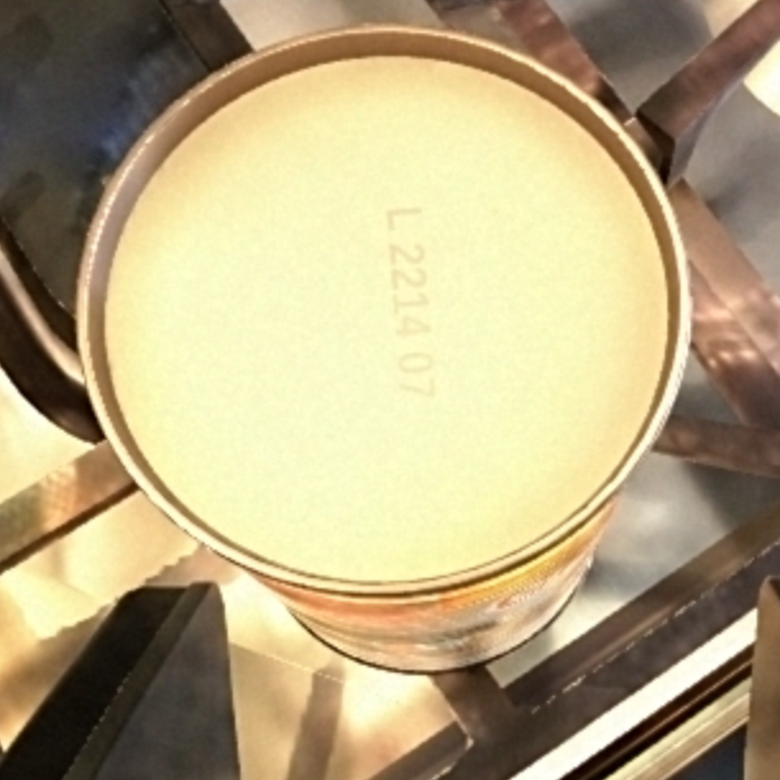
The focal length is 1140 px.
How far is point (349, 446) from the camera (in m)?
0.139
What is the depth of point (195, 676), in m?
0.081
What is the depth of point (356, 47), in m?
0.149
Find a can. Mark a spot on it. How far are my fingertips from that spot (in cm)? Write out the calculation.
Where the fingertips would meet: pixel (498, 684), depth ≈ 9.3 cm
Can: pixel (487, 285), depth ≈ 14.4 cm
Ahead = object depth - fingertip depth = 14.4 - 9.3 = 5.1 cm
Right of the fingertips ≈ -0.2 cm
Down from the fingertips ≈ -4.2 cm
Straight-line distance = √(ahead² + right² + down²) = √(5.1² + (-0.2)² + (-4.2)²) = 6.6 cm
